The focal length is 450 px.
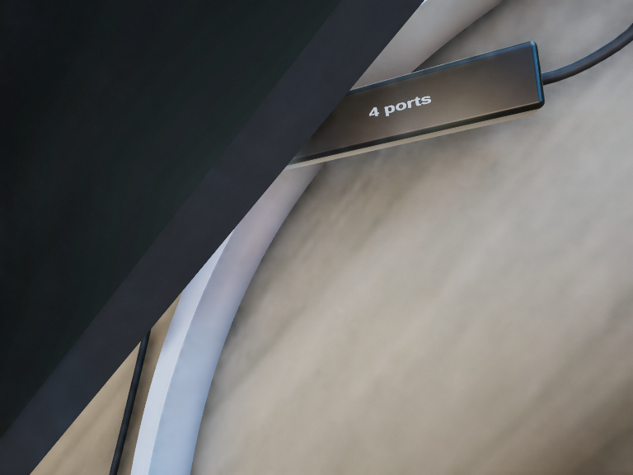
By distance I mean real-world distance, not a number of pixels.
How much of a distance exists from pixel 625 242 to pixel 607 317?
22mm

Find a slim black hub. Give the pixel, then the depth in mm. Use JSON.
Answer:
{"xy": [365, 114], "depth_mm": 140}

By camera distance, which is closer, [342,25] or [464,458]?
[342,25]

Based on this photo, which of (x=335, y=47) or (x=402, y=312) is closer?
(x=335, y=47)

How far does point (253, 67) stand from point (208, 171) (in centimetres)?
1.7

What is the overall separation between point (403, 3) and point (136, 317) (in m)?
0.068

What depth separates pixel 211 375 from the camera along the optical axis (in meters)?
0.191

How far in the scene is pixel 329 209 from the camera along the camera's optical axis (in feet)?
0.603

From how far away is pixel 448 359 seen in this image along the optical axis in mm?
145

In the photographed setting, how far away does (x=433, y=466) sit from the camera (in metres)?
0.140

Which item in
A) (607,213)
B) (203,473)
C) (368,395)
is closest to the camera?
(607,213)

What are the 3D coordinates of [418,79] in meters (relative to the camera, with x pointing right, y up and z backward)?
(0.031, 0.047, -0.134)

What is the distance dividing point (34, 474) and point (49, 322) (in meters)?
0.230

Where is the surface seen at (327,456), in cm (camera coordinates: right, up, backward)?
(0.4, -7.7, -15.8)

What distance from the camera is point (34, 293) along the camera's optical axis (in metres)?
0.063

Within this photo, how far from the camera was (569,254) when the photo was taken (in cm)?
13.5

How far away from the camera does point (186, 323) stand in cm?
17.5

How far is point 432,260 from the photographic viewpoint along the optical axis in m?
0.156
